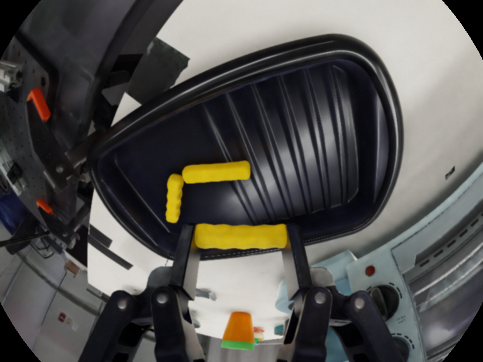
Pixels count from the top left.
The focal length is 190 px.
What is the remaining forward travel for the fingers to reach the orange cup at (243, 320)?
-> 0.8 cm
